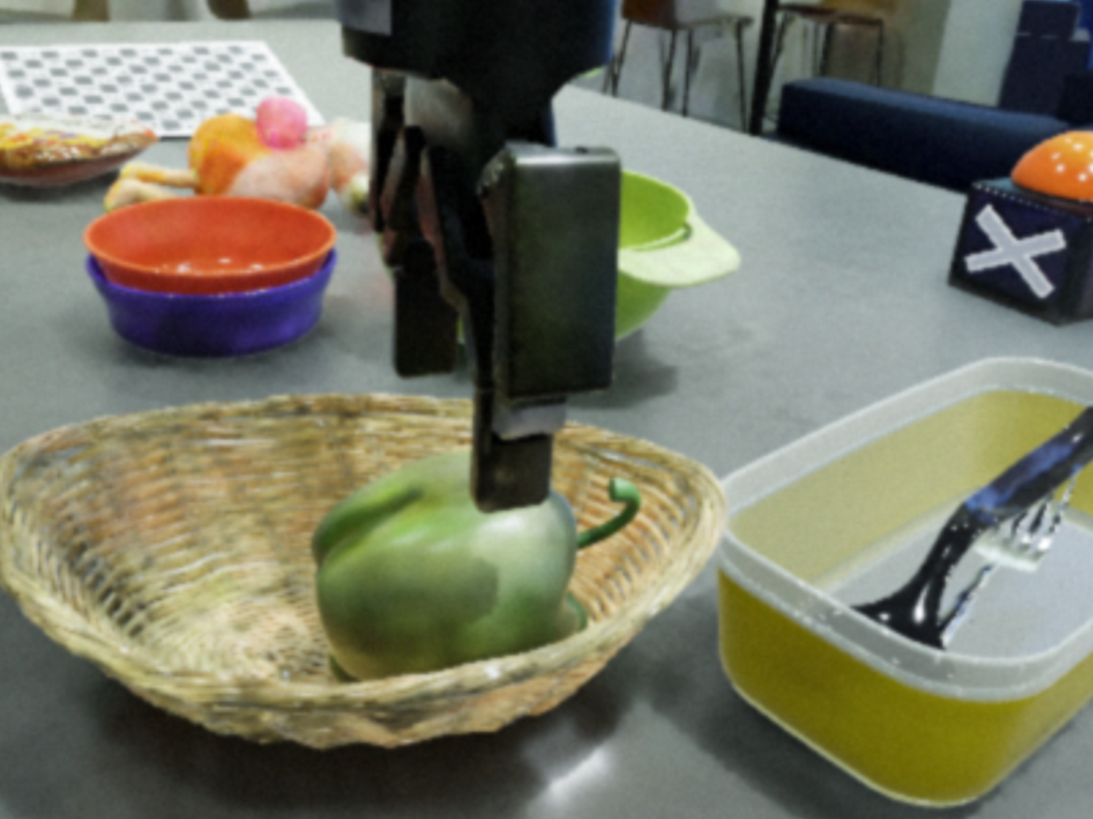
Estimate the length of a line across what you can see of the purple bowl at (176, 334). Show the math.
True size ≈ 11.5 cm
Edge pixels: (106, 308), (321, 303)
Apparent size = sqrt((321 - 106)^2 + (308 - 303)^2) = 215 px
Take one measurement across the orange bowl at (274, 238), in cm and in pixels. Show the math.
True size ≈ 13.6 cm
Edge pixels: (85, 245), (332, 245)
Apparent size = 332 - 85 = 247 px
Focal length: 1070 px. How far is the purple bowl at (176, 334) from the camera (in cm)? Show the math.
Depth = focal length * true size / apparent size = 1070 * 11.5 / 215 = 57.2 cm
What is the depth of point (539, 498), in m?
0.296
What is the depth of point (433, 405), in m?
0.418
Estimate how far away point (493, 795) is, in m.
0.322
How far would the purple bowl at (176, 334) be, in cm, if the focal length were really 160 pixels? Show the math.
Depth = focal length * true size / apparent size = 160 * 11.5 / 215 = 8.6 cm
